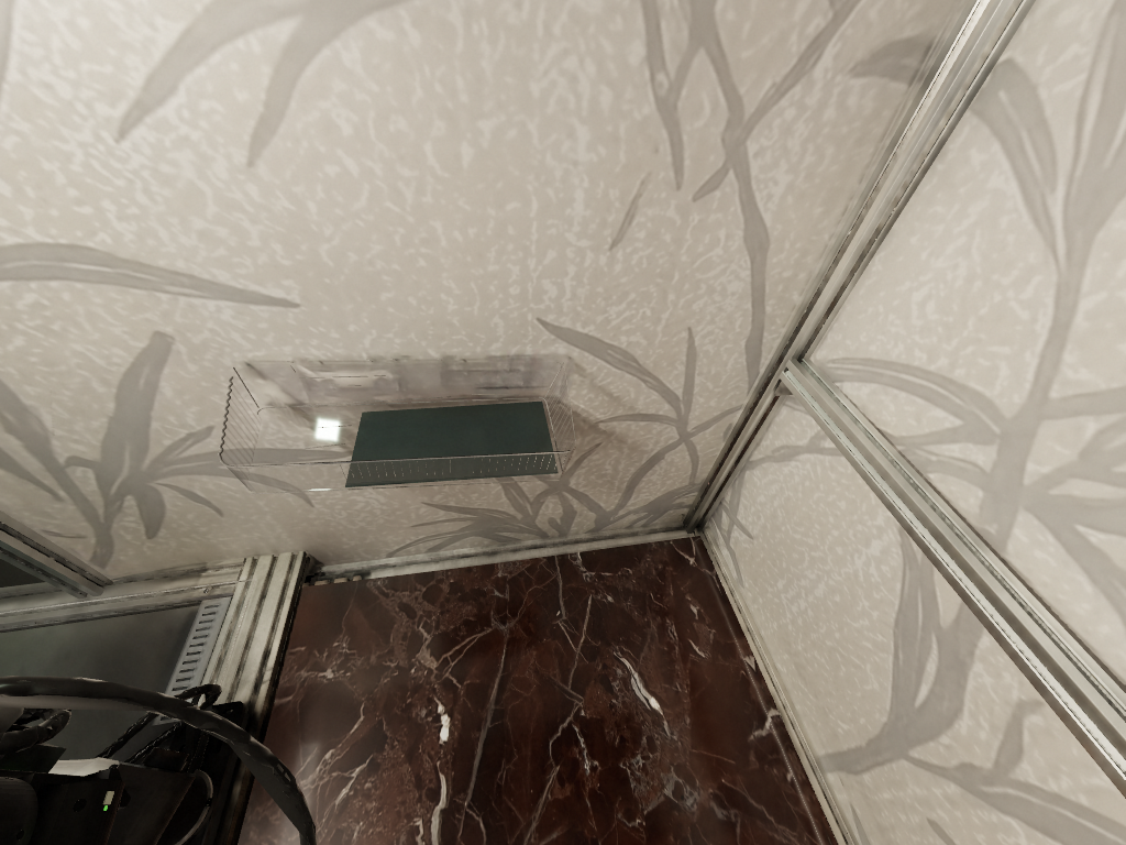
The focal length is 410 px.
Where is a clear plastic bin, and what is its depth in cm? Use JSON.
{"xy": [293, 420], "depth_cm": 47.8}
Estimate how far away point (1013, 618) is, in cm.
31.4
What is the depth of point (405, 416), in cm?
49.1
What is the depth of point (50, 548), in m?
0.57
